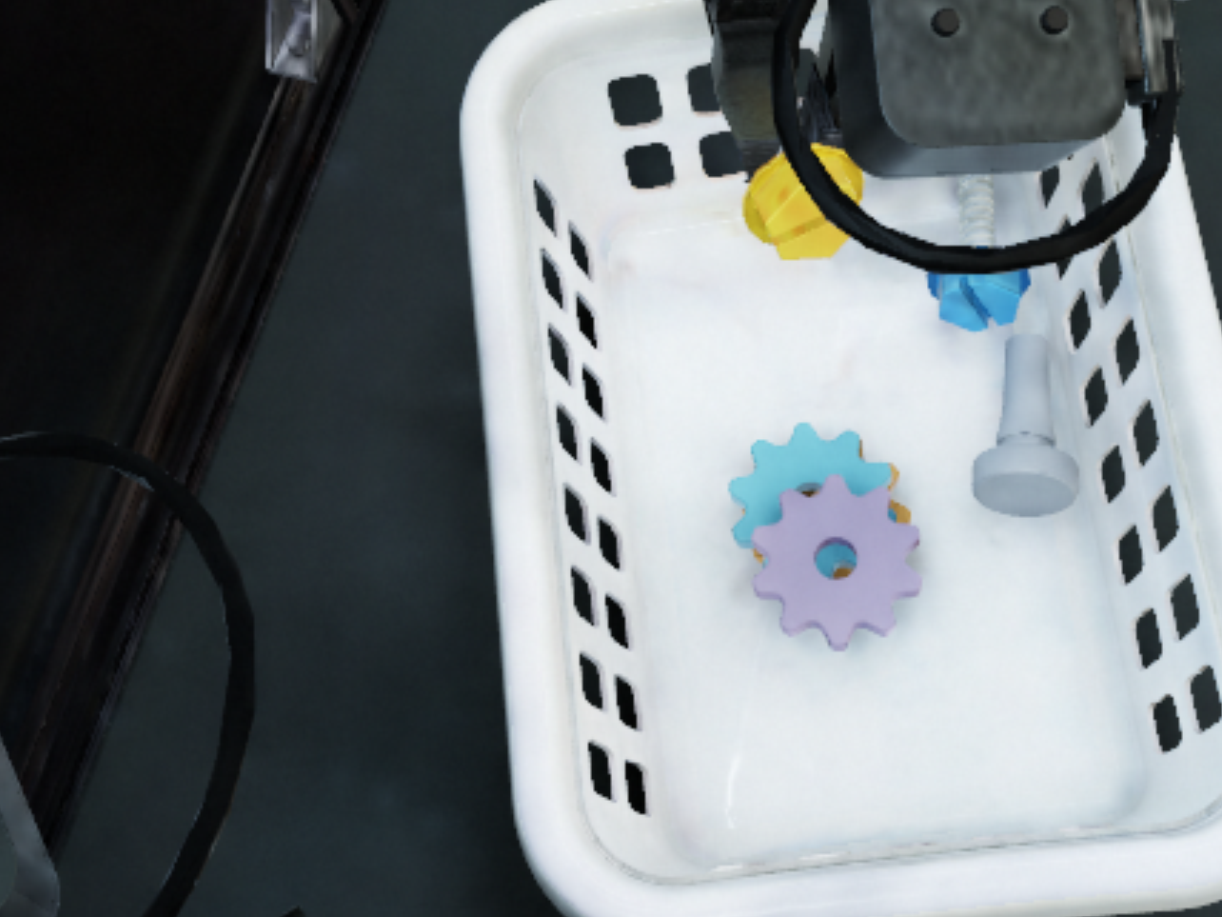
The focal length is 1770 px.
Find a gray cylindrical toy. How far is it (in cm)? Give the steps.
Position in the image: (1040, 478)
Opposite edges: (1024, 334), (1024, 516)
Span in the image = 516 - 334 = 182 px
Actual span: about 5.9 cm
Depth = focal length * actual span / span in the image = 1770 * 5.9 / 182 = 57.4 cm
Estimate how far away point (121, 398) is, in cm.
61.2
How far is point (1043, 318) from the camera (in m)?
0.584
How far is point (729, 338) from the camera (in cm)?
60.3
